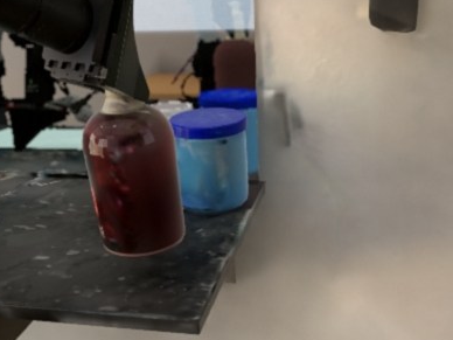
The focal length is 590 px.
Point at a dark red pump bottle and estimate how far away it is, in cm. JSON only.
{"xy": [144, 180], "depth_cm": 61.6}
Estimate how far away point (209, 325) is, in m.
1.11
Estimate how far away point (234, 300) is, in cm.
107.7
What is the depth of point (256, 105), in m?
0.91
